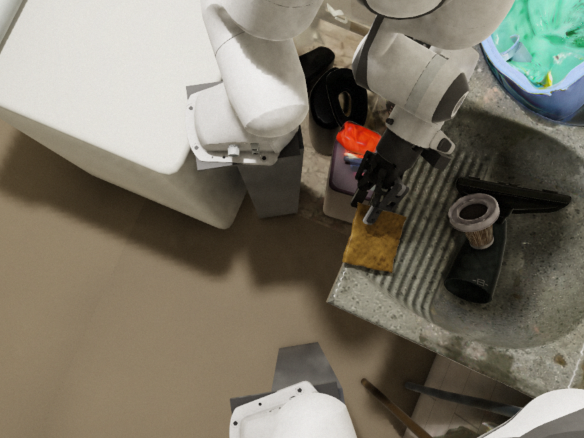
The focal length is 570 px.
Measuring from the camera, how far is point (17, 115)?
1231 millimetres

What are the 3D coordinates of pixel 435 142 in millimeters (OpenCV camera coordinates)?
(249, -132, 982)

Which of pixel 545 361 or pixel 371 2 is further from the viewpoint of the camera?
pixel 545 361

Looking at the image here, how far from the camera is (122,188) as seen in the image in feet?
6.832

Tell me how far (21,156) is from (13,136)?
7.8 cm

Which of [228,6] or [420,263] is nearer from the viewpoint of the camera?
[228,6]

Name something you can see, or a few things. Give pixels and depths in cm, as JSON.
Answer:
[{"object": "black vacuum floor nozzle", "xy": [532, 199], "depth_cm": 120.4}, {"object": "brown pole", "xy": [423, 433], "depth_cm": 141.2}, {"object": "black vacuum dust cup", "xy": [470, 270], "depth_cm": 118.2}]

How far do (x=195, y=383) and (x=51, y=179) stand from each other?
0.904m

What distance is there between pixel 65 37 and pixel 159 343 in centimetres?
114.2

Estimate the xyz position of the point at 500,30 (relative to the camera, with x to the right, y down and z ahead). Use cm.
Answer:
(42.8, -38.6, 116.6)

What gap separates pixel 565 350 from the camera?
3.533 feet

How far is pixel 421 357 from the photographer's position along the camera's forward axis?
2.011m

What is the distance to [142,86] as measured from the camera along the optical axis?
3.964 feet

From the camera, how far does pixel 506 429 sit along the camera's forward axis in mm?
502

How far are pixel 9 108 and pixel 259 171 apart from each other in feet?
1.772

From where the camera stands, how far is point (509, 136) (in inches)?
46.86

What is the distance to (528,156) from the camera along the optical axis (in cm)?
121.9

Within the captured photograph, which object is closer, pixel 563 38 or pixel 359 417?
pixel 563 38
